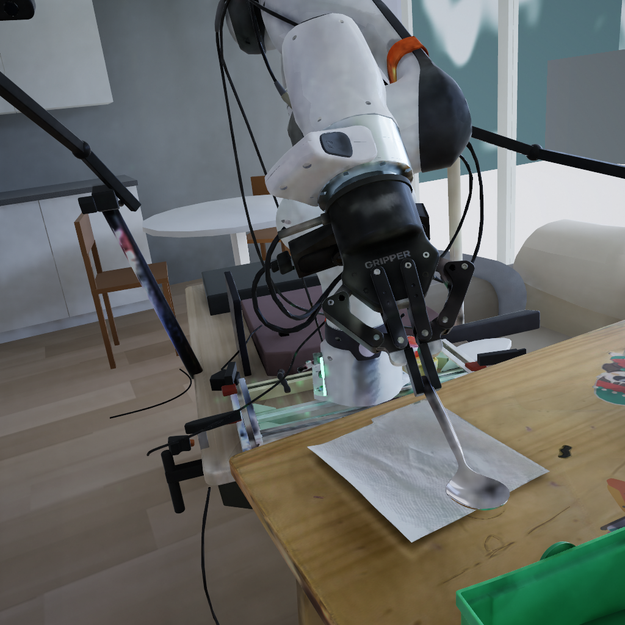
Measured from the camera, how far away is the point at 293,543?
424 millimetres

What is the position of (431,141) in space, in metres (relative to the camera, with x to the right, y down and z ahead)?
(0.118, -0.169, 0.565)

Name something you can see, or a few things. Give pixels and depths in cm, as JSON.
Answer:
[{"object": "silver spoon", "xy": [487, 492], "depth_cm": 33.9}, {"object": "thin black panel", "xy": [231, 292], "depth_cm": 123.8}]

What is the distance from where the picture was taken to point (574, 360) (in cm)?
65.4

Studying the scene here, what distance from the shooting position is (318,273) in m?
0.96

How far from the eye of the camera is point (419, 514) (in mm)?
434

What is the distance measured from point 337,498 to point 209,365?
934 millimetres

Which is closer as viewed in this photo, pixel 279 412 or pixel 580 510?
pixel 580 510

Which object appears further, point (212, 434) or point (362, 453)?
point (212, 434)

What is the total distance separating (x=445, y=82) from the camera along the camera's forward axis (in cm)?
56.0

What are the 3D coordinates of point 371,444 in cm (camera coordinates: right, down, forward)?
(5.5, 12.3, 53.2)

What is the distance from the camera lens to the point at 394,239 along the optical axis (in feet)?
1.55

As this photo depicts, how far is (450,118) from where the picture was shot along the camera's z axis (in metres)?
0.56

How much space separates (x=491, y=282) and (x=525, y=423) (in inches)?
73.61

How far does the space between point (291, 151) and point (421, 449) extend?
28.4cm

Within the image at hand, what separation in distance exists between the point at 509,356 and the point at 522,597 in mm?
866

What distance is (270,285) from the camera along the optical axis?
0.52 m

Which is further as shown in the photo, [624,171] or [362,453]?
[624,171]
